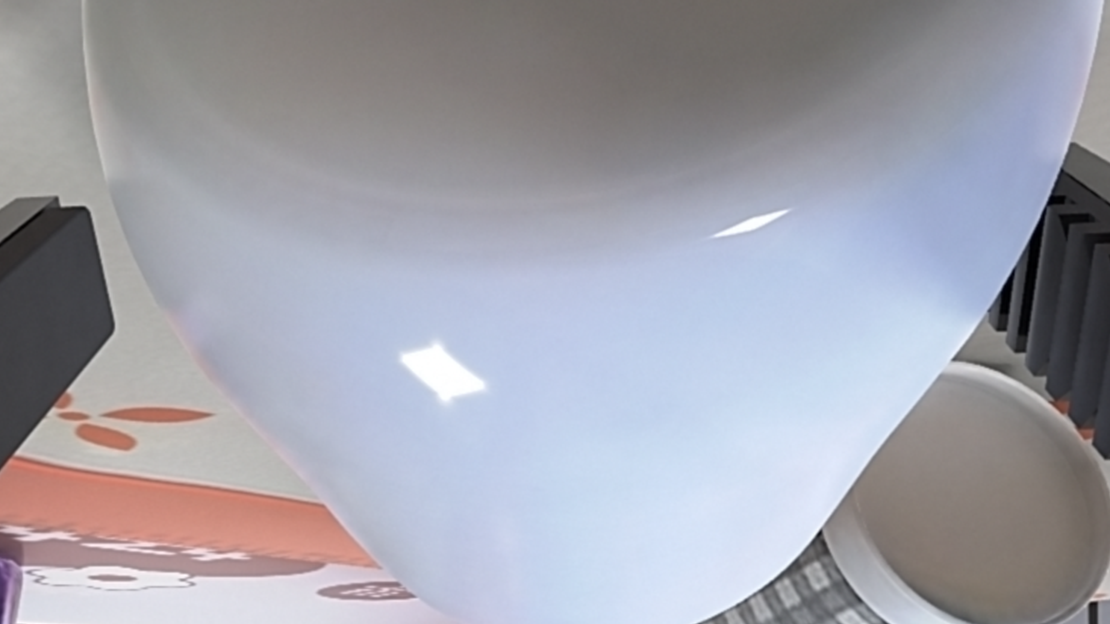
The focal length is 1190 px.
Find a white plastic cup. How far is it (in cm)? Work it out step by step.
Pixel: (670, 58)
Endpoints: (99, 155), (1064, 155)
Apparent size = 1064 - 99 = 965 px
True size ≈ 5.0 cm
Distance = focal length × true size / apparent size = 1190 × 5.0 / 965 = 6.2 cm
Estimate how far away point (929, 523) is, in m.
0.221
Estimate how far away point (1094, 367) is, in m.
0.075
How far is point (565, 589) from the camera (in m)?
0.106
